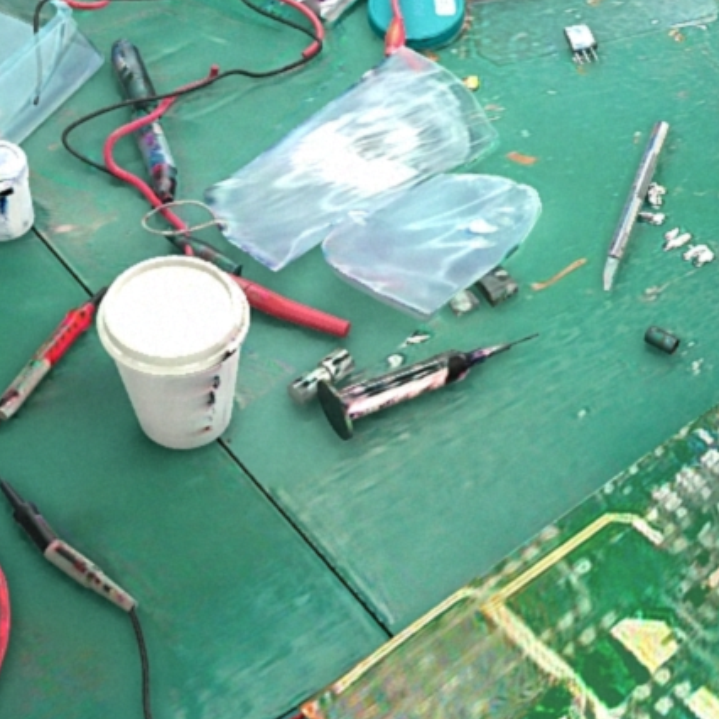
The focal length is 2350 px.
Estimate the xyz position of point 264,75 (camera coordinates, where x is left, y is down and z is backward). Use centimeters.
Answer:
(6.1, -18.2, -150.7)

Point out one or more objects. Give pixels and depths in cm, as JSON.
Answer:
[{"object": "probe", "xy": [93, 573], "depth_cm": 125.9}, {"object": "clear plastic bag", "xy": [427, 115], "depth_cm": 146.5}, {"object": "clear plastic sheet", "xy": [566, 0], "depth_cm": 154.7}, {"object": "green circuit board", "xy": [643, 689], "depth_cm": 118.0}]

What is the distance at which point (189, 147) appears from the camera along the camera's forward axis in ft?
4.831

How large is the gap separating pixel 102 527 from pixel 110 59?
1.172 ft

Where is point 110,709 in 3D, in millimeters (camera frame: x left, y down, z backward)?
(129, 182, -1219)

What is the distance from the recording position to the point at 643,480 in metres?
1.261

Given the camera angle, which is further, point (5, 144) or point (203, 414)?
point (5, 144)

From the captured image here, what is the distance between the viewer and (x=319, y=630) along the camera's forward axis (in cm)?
124.8

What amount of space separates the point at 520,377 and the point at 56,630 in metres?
0.305

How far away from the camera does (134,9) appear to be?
1.553m

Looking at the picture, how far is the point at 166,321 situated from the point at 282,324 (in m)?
0.133

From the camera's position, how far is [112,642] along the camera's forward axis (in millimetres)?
1245

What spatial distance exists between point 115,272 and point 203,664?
28.1 centimetres

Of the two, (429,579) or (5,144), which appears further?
(5,144)

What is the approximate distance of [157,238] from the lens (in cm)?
142.5

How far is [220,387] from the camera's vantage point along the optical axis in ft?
4.206

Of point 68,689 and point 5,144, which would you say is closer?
point 68,689

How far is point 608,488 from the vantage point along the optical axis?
4.126 feet
